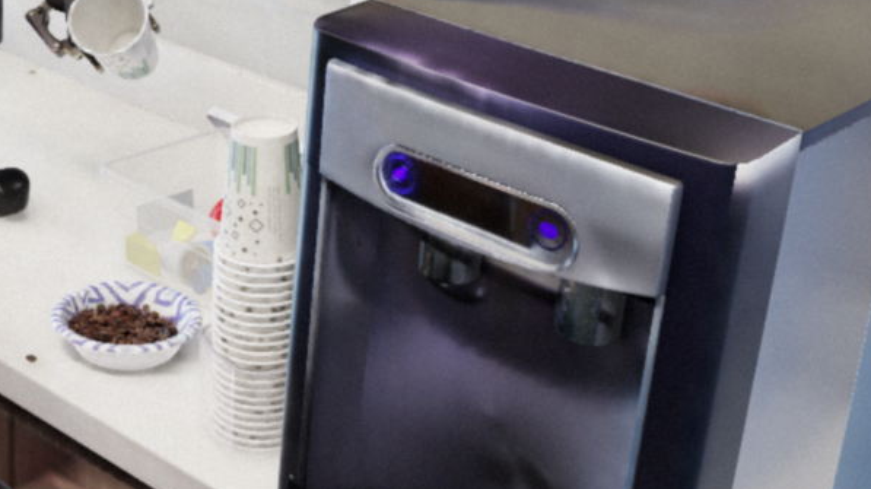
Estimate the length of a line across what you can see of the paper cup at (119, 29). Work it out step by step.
Physical size ~ 8.0 cm
Edge pixels: (93, 56), (146, 3)
Apparent size = sqrt((146 - 93)**2 + (56 - 3)**2) = 75 px
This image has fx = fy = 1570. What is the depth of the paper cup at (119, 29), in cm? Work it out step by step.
Distance = focal length * physical size / apparent size = 1570 * 8.0 / 75 = 167.5 cm
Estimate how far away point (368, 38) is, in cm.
114.9
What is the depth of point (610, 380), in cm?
113.9
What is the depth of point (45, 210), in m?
1.894
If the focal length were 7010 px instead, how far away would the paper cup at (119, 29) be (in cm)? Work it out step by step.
Distance = focal length * physical size / apparent size = 7010 * 8.0 / 75 = 747.7 cm
